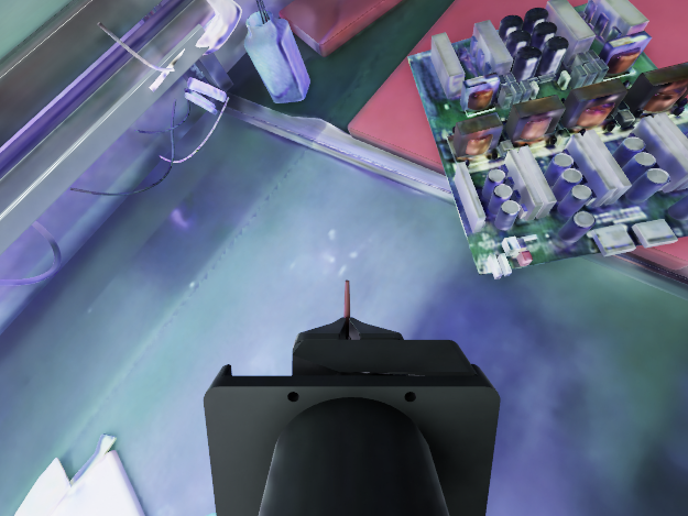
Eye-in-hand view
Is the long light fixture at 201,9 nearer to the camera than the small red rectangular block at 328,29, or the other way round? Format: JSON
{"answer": "long light fixture"}
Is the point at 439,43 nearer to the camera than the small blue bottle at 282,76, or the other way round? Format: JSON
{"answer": "point at 439,43"}
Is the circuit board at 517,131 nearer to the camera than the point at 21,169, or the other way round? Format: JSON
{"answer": "point at 21,169"}
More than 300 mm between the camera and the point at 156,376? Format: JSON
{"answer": true}
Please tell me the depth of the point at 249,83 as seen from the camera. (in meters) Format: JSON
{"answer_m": 0.571}
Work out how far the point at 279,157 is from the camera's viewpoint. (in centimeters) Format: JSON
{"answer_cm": 48.4}
